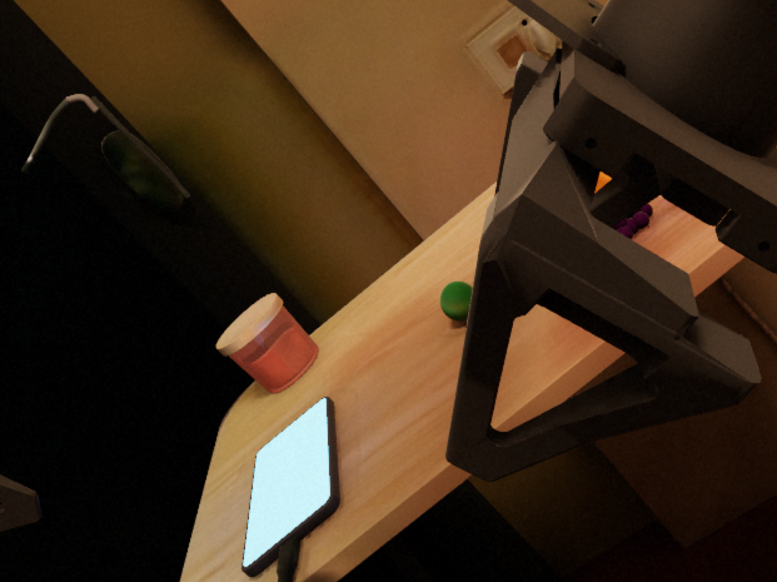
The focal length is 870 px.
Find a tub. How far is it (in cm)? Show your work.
Position in the image: (273, 358)
Edge pixels: (252, 377), (303, 330)
Apparent span = √((303 - 252)² + (377 - 330)²) = 69 px
Real span ≈ 6.1 cm
Depth = focal length · real span / apparent span = 870 · 6.1 / 69 = 76.9 cm
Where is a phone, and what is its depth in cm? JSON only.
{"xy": [284, 482], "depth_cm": 58.9}
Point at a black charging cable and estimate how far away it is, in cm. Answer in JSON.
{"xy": [289, 558], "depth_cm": 50.1}
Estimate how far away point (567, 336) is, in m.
0.507
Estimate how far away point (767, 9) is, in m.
0.189
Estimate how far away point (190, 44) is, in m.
1.070
